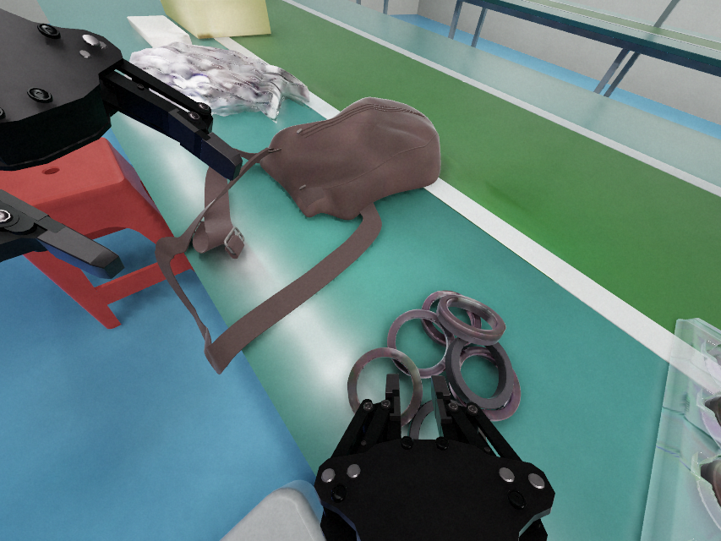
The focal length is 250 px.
Q: Which is further off, pixel [467, 435] or the brown bag located at [366, 172]?
[1] the brown bag located at [366, 172] [2] pixel [467, 435]
A: 1
Q: depth from camera for pixel [285, 521]
[1] 106.2 centimeters [2] 49.6 centimeters
A: 2
Q: How far does pixel [528, 174] lie from the point of view of this shot?
[1] 149.2 centimeters [2] 77.2 centimeters [3] 40.0 centimeters [4] 288.3 centimeters
A: 3
Q: Depth to pixel [513, 73], please.
[1] 71.8 centimeters [2] 47.4 centimeters [3] 164.7 centimeters [4] 108.7 centimeters
A: 1
